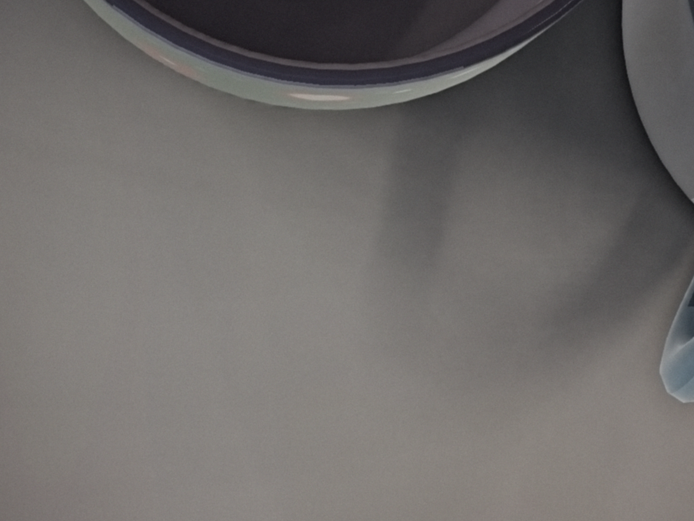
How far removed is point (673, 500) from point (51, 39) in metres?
0.16

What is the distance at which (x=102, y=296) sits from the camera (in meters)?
0.65

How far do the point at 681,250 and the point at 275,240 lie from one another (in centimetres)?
8.3

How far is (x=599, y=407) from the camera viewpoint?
0.65 metres

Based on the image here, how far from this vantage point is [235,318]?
64.8 cm

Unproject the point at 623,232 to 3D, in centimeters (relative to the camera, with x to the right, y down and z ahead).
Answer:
(5.6, -0.6, 65.6)

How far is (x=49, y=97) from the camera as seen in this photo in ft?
2.13

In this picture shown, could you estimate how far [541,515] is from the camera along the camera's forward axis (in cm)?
64.9

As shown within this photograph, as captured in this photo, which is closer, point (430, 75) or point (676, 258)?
point (430, 75)

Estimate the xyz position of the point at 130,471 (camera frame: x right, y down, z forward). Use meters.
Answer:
(-0.043, 0.042, 0.643)

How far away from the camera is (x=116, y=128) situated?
65.0 centimetres

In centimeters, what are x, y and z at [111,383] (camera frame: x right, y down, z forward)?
(-4.7, 2.4, 64.5)

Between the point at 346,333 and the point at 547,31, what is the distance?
0.244ft

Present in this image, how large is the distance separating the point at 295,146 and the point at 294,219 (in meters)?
0.01

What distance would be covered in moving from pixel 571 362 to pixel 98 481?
0.10m

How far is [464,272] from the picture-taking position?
653mm

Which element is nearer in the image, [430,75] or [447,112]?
[430,75]

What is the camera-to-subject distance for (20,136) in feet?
2.13

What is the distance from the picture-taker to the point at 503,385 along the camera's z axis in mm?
651

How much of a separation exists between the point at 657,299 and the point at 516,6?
0.07 meters

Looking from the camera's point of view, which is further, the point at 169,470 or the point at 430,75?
the point at 169,470
